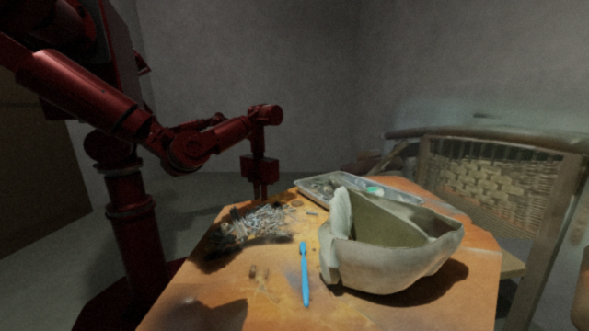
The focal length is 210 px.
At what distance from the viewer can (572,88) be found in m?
0.880

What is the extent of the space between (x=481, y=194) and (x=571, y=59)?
0.661m

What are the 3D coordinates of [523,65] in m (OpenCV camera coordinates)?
(1.143, -0.499, 1.044)

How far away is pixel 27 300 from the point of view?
1189 mm

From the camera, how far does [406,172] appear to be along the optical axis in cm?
196.3

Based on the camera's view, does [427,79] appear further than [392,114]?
No

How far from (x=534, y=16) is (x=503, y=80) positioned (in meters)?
0.286

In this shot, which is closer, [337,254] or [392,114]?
[337,254]

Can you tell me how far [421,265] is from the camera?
0.362 m

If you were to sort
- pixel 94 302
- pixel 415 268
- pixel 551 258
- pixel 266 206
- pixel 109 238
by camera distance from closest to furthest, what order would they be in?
pixel 415 268, pixel 266 206, pixel 551 258, pixel 94 302, pixel 109 238

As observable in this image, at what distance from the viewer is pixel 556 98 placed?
931mm

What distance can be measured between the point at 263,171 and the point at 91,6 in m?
0.554

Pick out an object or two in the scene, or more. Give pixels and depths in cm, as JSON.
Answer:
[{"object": "open container", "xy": [377, 255], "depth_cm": 34.9}, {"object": "blue toothbrush", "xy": [302, 253], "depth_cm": 50.5}]

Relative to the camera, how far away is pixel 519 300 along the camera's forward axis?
0.913m

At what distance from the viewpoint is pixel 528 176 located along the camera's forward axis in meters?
0.886

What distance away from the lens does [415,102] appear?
1801 mm

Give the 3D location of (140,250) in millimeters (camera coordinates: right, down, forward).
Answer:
(-548, 303, 743)

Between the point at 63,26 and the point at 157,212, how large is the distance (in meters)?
2.128
